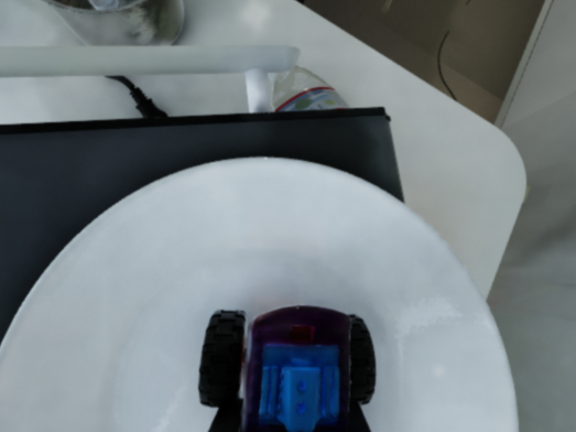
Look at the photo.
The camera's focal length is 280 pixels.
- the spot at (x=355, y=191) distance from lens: 10.8 centimeters
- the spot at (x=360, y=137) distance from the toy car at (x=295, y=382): 10.7 centimeters
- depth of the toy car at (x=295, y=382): 6.3 centimeters
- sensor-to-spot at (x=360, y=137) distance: 13.2 centimeters
